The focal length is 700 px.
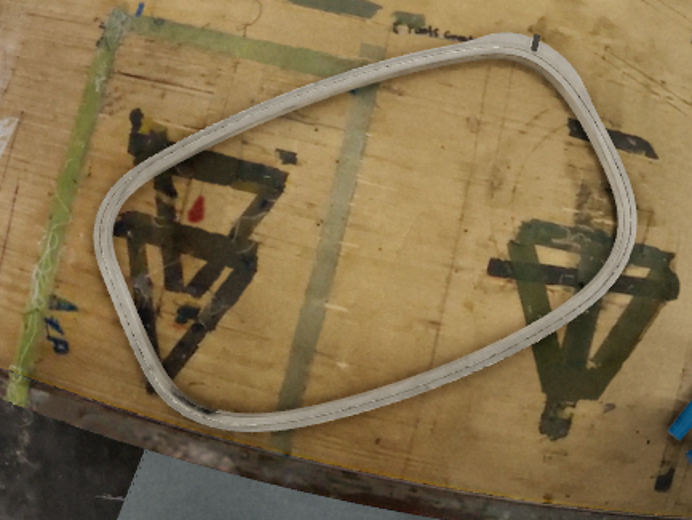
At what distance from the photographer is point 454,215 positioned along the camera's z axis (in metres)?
0.472

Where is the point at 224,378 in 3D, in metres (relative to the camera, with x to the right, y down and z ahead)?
(-0.082, 0.082, 0.469)

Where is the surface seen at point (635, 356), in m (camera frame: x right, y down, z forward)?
(0.207, 0.074, 0.471)

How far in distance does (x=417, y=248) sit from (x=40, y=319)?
0.273 m

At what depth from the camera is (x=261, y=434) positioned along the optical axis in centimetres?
46.8

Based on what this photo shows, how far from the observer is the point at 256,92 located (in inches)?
18.64

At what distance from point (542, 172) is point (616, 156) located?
0.055 m

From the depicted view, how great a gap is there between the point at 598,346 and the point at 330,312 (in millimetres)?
191

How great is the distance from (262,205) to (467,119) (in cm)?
15.4

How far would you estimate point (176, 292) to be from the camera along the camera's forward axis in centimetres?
47.0

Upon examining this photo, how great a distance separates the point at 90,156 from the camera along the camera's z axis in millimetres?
472

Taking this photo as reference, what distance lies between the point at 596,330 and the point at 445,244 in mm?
126

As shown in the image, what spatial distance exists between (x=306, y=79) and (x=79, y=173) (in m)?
0.177

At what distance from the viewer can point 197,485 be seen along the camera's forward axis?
2.983 ft

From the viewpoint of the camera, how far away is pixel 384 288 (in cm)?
47.1

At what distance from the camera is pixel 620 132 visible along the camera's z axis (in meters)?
0.475

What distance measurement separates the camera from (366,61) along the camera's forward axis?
474 millimetres

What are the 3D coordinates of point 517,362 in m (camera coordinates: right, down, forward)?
(0.118, 0.072, 0.470)
